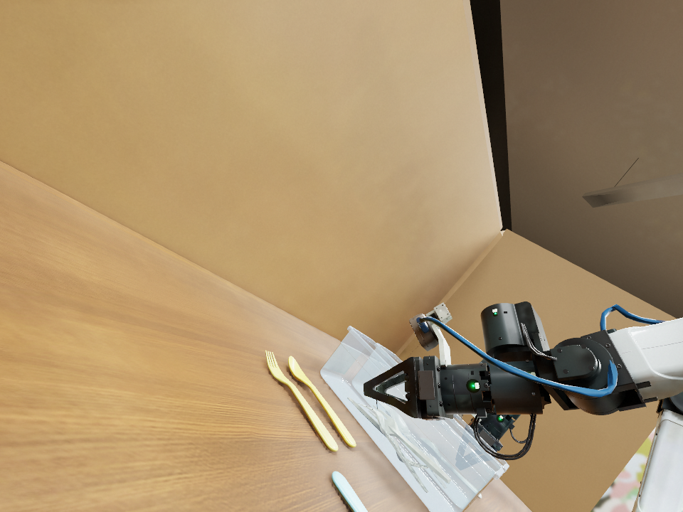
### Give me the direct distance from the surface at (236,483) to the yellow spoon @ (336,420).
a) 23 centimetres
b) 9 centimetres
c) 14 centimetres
a)

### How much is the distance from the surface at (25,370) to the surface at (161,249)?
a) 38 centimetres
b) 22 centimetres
a)

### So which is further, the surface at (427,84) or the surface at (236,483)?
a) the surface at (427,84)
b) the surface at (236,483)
a)

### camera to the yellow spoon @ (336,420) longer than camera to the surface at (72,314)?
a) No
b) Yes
b)

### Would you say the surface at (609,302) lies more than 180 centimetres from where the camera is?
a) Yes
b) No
b)

